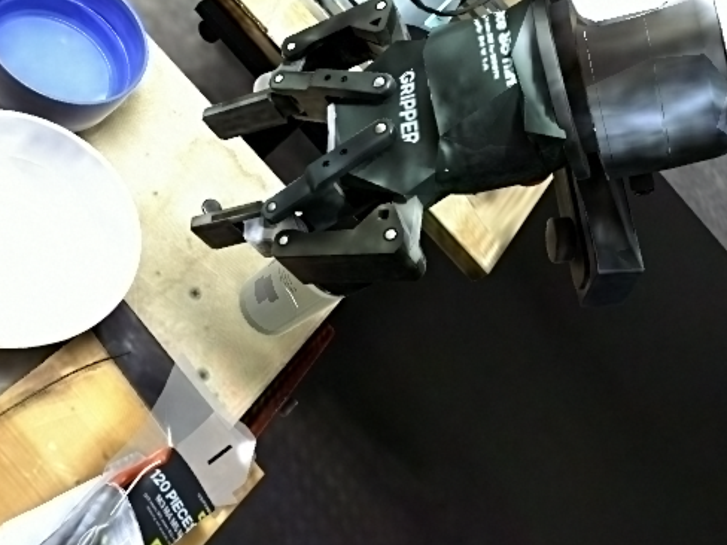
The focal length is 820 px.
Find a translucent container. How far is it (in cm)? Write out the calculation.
Pixel: (267, 289)
Opposite edges: (267, 263), (302, 322)
Apparent size = √((302 − 267)² + (322 − 263)²) = 69 px
Real size ≈ 4.5 cm
Depth = focal length × real size ÷ apparent size = 820 × 4.5 ÷ 69 = 53.5 cm
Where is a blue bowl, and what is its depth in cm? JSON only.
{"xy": [78, 73], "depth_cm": 57.3}
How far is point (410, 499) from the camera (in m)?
1.677
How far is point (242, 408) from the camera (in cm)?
53.4
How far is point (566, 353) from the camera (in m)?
2.093
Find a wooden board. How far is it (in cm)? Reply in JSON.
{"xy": [87, 402], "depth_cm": 46.4}
